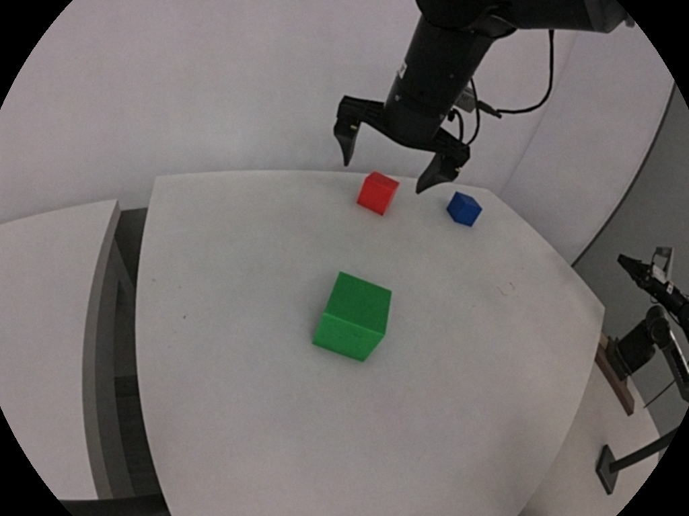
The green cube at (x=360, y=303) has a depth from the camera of 20.6 centimetres.
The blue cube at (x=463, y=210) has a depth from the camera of 48.5 centimetres.
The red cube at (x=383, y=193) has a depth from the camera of 40.3 centimetres.
